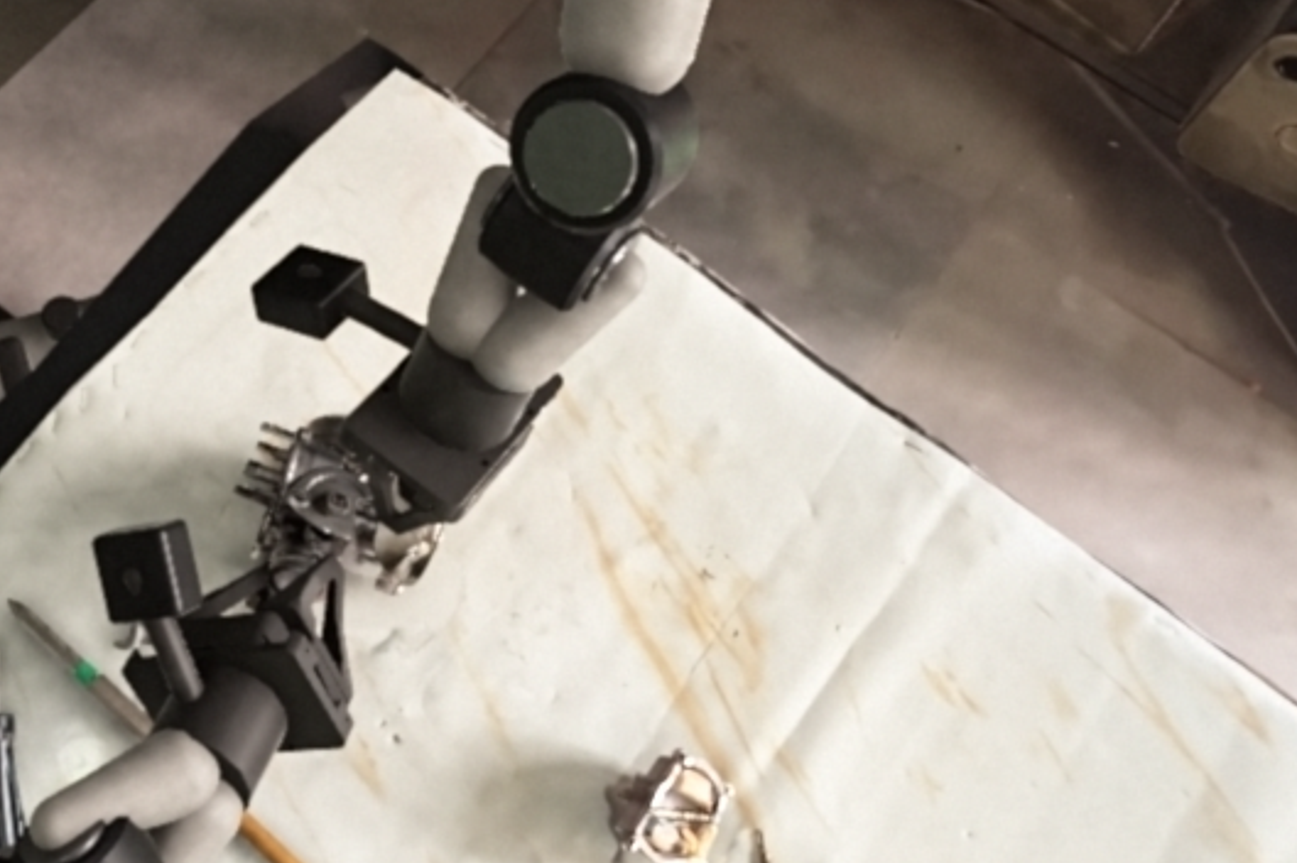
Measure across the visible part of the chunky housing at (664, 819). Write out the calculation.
True span ≈ 5.5 cm
Edges: (650, 860), (688, 756)
Apparent span = sqrt((688 - 650)^2 + (860 - 756)^2) = 111 px
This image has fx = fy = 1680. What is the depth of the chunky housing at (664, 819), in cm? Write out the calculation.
Depth = focal length * true span / apparent span = 1680 * 5.5 / 111 = 83.2 cm
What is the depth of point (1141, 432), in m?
1.897
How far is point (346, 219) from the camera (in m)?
1.028
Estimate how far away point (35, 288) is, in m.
1.877
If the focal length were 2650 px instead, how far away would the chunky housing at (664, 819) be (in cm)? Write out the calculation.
Depth = focal length * true span / apparent span = 2650 * 5.5 / 111 = 131.3 cm
